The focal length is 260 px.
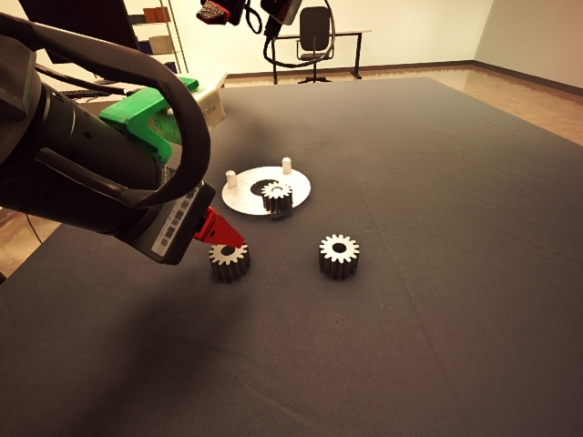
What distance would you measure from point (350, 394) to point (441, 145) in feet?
1.629

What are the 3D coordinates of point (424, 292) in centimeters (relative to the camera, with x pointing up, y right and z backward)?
(-7.4, 13.3, -25.9)

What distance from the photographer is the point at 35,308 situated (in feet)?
0.868

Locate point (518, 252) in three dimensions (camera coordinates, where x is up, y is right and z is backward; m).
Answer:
(-0.039, 0.256, -0.294)

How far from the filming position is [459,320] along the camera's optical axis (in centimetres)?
23.6

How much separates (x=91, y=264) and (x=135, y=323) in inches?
4.60

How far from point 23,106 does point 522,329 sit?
34.9 centimetres

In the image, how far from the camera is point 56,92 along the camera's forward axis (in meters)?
0.113

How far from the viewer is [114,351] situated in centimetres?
22.7

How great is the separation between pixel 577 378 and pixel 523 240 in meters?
0.157

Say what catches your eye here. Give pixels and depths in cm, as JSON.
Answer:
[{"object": "planetary gear", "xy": [237, 261], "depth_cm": 26.8}, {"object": "silver carrier plate", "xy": [250, 202], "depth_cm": 37.9}]

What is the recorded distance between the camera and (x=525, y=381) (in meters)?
0.196

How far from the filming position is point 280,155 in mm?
514

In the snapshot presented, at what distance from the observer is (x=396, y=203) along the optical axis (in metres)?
0.376

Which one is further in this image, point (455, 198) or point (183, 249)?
point (455, 198)

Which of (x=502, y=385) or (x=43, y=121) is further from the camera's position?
(x=502, y=385)

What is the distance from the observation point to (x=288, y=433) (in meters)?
0.178

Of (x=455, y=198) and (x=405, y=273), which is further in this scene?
(x=455, y=198)
